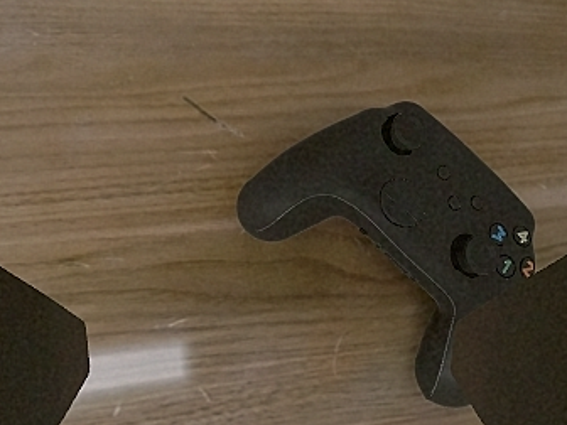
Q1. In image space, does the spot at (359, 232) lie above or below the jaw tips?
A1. Above

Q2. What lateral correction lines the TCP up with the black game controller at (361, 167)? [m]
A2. 0.044 m right

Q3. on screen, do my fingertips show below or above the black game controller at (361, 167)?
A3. Below

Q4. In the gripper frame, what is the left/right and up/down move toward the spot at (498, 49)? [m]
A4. 0.151 m right / 0.067 m up

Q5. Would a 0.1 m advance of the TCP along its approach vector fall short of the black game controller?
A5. Yes

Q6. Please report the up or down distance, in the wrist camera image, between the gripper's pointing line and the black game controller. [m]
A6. 0.011 m up

